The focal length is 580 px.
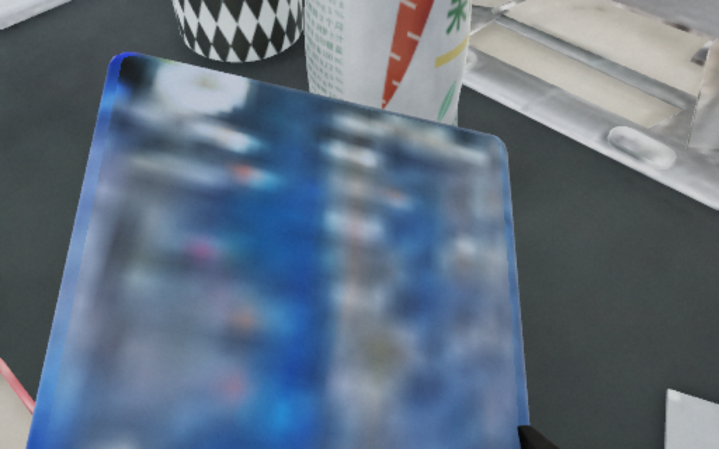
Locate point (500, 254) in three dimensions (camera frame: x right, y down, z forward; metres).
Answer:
(0.029, 0.006, 0.121)

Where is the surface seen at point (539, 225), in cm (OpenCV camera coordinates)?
(8.5, 0.0, 27.4)

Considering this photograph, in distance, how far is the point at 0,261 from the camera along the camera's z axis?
0.840 feet

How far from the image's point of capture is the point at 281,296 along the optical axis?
0.096m

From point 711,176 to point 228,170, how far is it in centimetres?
27.6

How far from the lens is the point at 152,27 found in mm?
376

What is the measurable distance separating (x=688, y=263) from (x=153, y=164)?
246 mm

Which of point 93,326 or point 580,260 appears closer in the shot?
point 93,326

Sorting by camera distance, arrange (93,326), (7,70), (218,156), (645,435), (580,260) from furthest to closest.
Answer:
1. (7,70)
2. (580,260)
3. (645,435)
4. (218,156)
5. (93,326)

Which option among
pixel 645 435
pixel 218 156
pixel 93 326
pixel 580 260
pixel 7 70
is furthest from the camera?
pixel 7 70

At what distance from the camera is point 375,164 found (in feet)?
0.391

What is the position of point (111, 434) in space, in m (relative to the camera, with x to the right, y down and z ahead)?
(-0.032, 0.027, 0.076)

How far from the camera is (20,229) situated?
0.268 m

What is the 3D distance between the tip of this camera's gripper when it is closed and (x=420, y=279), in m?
0.034

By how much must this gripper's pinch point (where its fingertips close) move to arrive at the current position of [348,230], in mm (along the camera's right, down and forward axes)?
(0, -41, 2)

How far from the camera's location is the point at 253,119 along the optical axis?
0.112 metres

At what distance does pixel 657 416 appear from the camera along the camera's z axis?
216mm

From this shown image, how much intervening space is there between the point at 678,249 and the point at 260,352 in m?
0.239

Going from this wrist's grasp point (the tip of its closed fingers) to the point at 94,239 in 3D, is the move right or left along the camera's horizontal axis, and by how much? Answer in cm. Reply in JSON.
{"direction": "left", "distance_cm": 3.9}

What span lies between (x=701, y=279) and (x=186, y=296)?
24.3cm

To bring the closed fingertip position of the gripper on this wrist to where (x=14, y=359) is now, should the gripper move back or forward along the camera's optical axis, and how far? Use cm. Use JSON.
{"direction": "forward", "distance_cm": 12.0}

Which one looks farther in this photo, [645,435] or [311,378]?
[645,435]

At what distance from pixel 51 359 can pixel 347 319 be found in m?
0.044

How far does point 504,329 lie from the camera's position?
112mm

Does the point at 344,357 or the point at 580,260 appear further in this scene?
the point at 580,260

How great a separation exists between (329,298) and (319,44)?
0.131m

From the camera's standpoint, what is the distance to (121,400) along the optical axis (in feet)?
0.258
